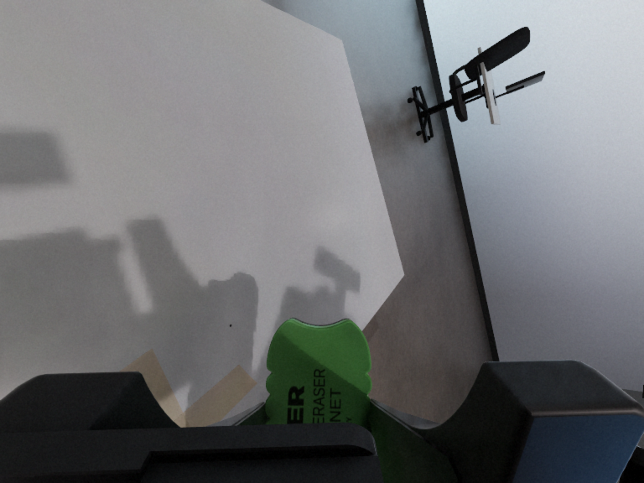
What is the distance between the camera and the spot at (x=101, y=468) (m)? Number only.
0.032
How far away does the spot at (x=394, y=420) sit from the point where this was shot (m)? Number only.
0.098
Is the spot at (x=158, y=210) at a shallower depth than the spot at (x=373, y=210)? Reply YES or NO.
YES
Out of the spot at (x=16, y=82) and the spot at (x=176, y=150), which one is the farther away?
spot at (x=176, y=150)
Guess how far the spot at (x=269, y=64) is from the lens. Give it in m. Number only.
0.280
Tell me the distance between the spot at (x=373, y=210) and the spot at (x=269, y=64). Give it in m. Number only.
0.237
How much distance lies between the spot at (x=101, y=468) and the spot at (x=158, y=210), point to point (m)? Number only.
0.175
